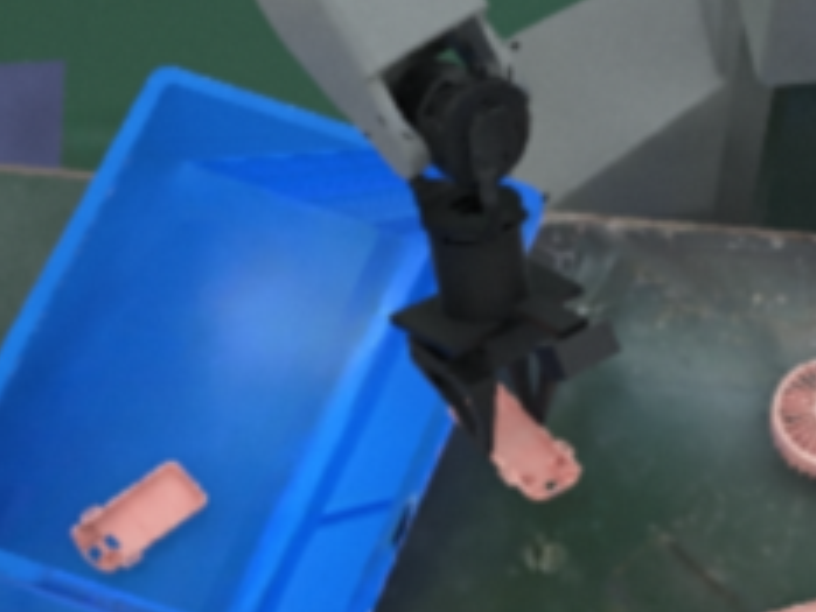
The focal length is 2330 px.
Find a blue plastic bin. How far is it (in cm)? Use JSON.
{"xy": [260, 204], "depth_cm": 173.0}
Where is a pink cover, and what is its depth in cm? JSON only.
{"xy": [527, 449], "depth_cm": 149.5}
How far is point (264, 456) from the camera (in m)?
1.639
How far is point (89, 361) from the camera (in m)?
1.659
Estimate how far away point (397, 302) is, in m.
1.704
